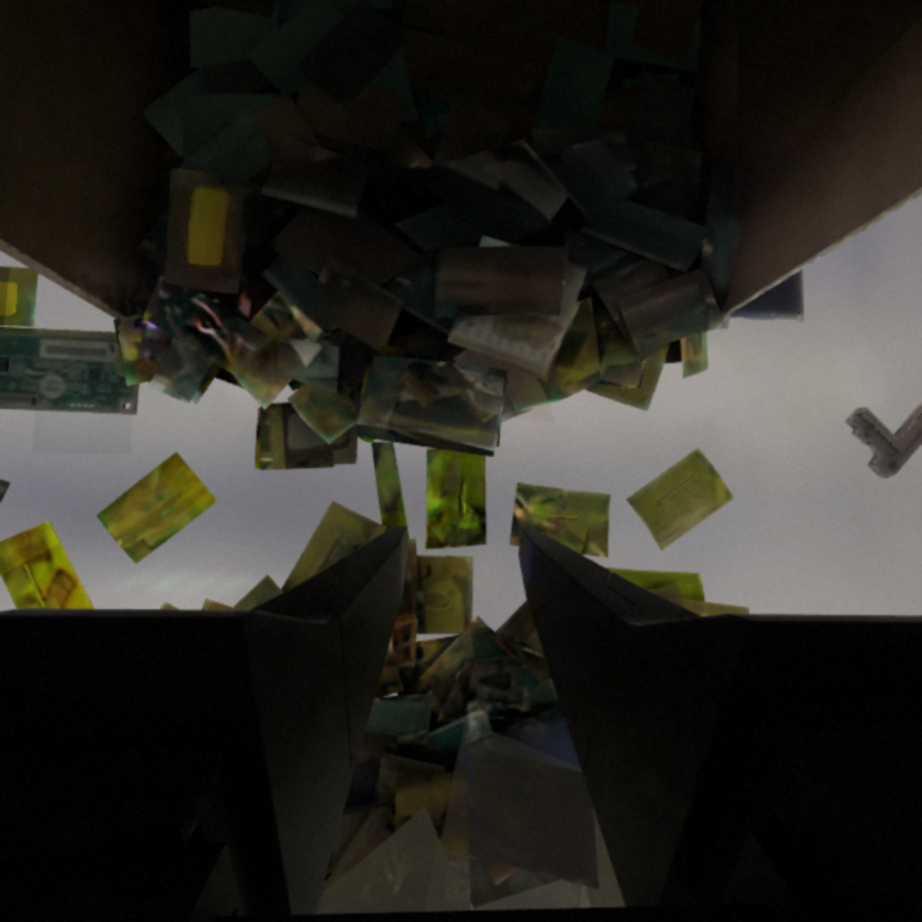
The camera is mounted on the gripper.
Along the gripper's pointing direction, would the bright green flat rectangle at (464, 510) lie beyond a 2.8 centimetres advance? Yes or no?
yes

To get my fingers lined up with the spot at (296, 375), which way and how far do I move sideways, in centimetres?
left by 6.1 centimetres

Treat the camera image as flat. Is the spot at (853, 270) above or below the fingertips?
above

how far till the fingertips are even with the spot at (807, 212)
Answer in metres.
0.026 metres

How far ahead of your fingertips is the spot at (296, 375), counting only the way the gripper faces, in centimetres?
3.8 centimetres

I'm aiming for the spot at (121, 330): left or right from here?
left

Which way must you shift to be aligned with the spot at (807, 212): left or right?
right

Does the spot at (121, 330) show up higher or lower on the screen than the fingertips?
higher

